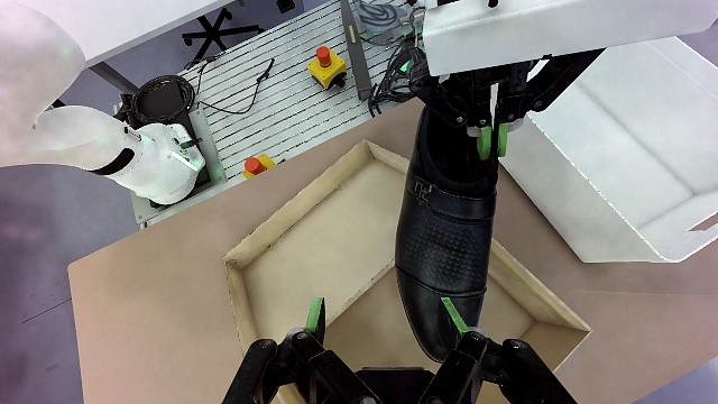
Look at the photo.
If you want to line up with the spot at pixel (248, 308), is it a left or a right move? left
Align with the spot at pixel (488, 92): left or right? right
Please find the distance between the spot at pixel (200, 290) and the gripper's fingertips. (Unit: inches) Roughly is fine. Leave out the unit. 17
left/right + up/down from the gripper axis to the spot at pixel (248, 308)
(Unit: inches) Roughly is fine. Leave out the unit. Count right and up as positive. (-7, -5)
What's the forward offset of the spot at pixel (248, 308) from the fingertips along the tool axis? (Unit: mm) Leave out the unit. 195
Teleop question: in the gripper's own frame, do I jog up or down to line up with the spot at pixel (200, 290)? down
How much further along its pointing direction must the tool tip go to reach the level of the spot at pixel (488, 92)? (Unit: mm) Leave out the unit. 21
